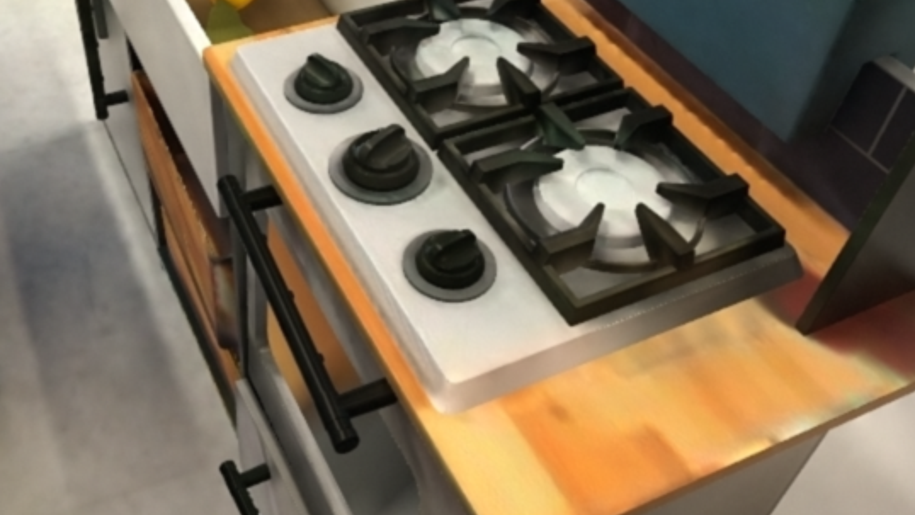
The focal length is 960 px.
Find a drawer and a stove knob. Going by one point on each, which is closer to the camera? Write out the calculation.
Drawer: at (274, 490), depth: about 87.6 cm
Stove knob: at (371, 169), depth: about 53.1 cm
Compare the depths: 53.1 < 87.6
Answer: stove knob
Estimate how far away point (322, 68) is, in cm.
58.8
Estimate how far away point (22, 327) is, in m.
1.195
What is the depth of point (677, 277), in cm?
48.8
